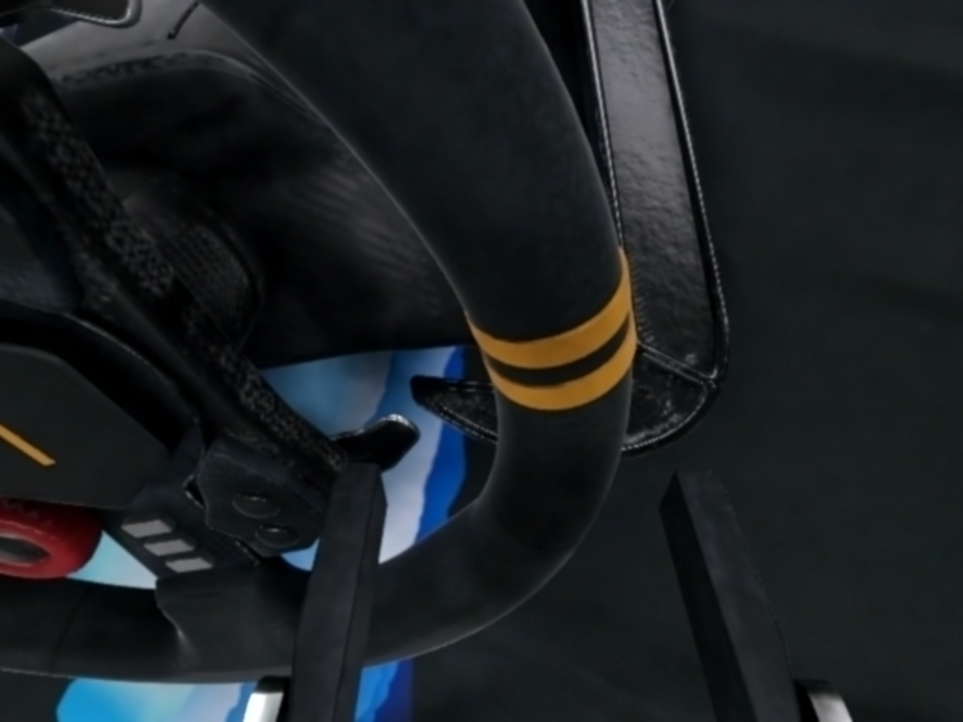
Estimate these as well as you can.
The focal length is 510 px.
### Looking at the gripper, is point x=772, y=184 off to its left or its right? Tell me briefly.
right

### Looking at the gripper, is point x=32, y=62 off to its left or its right? Tell me briefly.
left

### Looking at the gripper, is point x=723, y=259 off to its left or its right? Tell me briefly.
right

### What is the remaining forward travel for the fingers to reach point x=723, y=259? Tell me briefly.
14.5 centimeters from the fingertips.

